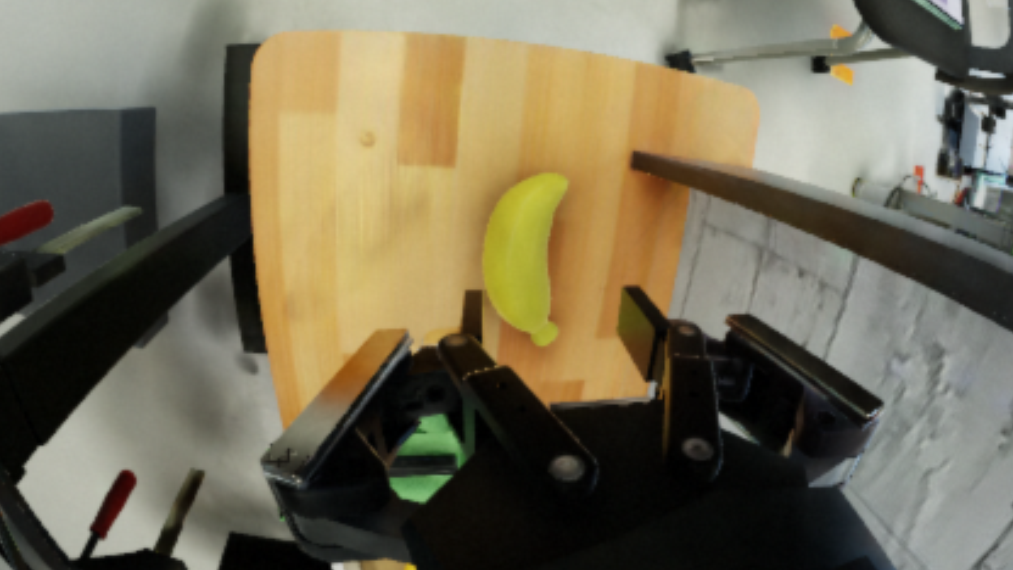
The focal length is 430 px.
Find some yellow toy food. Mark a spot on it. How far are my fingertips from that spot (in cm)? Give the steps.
Where the fingertips would meet: pixel (551, 304), depth ≈ 17.0 cm
Yellow toy food: pixel (515, 274), depth ≈ 19.8 cm
Forward = object depth - fingertip depth = 19.8 - 17.0 = 2.8 cm
Right of the fingertips ≈ -1.3 cm
Down from the fingertips ≈ -1.0 cm
Straight-line distance = sqrt(forward^2 + right^2 + down^2) = sqrt(2.8^2 + (-1.3)^2 + (-1.0)^2) = 3.2 cm
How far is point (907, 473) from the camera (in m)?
0.09
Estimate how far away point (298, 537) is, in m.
0.07
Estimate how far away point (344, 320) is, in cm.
22.6
